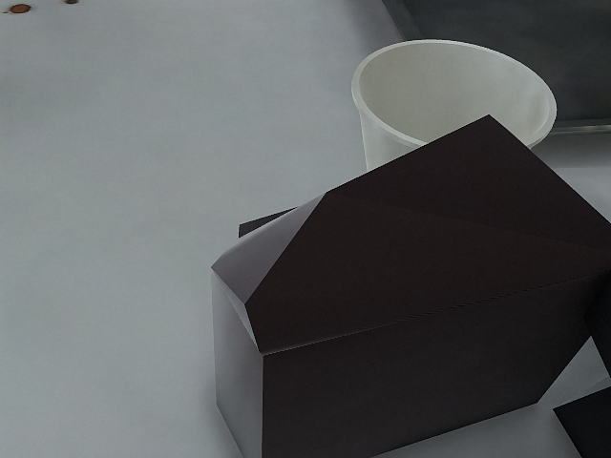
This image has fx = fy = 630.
camera range gap the spot at 580,62 over the spot at 216,267 - 27 centimeters
closer: the spot at 260,415 or the spot at 280,230 - The spot at 280,230
the spot at 589,106 depth value - 41 centimeters
the spot at 474,237–the spot at 216,267 distance - 7 centimeters
distance camera to the spot at 265,424 - 19 centimeters
dist the spot at 280,230 to the spot at 580,62 - 37 centimeters
